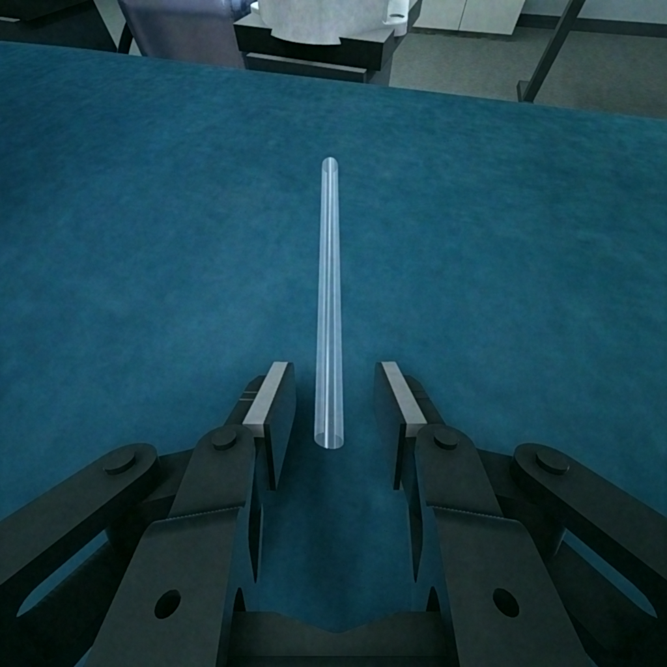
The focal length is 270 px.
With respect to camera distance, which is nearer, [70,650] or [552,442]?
[70,650]

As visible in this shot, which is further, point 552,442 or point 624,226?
point 624,226

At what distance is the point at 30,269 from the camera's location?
0.150 metres

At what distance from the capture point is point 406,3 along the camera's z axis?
0.323 meters

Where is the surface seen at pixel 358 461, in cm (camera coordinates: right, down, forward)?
(1.0, 4.9, 10.3)

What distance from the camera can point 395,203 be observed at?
0.177 m

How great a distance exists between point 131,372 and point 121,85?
322 mm

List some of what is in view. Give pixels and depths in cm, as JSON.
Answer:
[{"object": "clear straw", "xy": [330, 378], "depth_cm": 10.8}]

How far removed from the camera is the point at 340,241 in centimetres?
16.0

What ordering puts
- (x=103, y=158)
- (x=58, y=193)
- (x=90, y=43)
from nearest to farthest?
(x=58, y=193), (x=103, y=158), (x=90, y=43)

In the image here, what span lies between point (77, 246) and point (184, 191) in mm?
71

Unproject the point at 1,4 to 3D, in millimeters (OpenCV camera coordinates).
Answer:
(-448, -445, 365)

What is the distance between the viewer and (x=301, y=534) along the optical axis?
92mm

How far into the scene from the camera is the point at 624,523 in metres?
0.042

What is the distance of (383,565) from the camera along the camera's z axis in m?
0.088

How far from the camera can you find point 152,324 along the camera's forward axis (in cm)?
13.2

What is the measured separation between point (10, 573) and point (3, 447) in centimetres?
11.1

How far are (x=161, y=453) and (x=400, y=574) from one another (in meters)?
0.095
